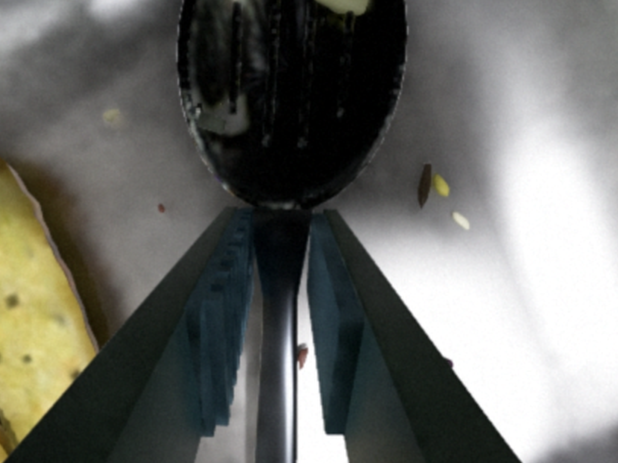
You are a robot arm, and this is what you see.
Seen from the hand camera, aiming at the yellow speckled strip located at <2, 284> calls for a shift down.
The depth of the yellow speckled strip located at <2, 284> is 0.107 meters.
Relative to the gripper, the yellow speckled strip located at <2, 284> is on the left.
